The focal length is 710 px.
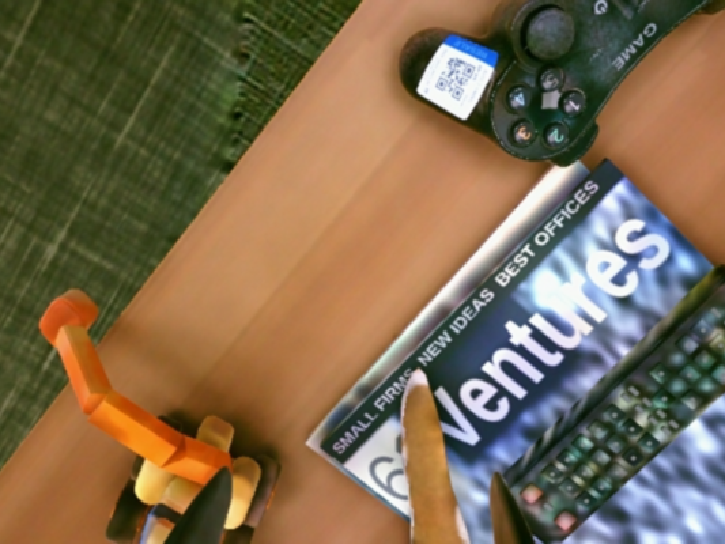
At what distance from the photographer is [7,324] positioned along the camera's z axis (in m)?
0.888

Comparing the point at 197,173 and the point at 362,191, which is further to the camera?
the point at 197,173

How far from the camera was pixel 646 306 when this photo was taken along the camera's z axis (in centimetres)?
34.7

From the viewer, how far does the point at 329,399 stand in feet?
1.253

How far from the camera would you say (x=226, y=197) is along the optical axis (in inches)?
14.01

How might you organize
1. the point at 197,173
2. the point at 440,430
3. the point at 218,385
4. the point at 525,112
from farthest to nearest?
the point at 197,173 → the point at 218,385 → the point at 440,430 → the point at 525,112

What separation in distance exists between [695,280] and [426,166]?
144mm

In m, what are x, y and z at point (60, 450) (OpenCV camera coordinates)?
(-0.168, 0.099, 0.398)

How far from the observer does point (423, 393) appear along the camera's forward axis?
353 millimetres

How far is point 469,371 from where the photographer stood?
361mm

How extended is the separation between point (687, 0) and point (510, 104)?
0.272 feet

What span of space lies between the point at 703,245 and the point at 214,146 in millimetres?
593

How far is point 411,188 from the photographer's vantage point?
1.147 feet

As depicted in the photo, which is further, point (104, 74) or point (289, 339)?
point (104, 74)

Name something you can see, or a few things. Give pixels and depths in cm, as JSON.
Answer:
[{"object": "black remote control", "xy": [562, 497], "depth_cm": 35.8}, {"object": "magazine", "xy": [563, 180], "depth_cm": 33.8}, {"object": "toy excavator", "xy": [165, 459], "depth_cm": 31.9}]

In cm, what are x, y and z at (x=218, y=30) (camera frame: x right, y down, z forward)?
(-15.9, -26.6, 78.3)

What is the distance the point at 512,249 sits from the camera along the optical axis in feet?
1.143

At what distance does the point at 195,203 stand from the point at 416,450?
55.3 centimetres
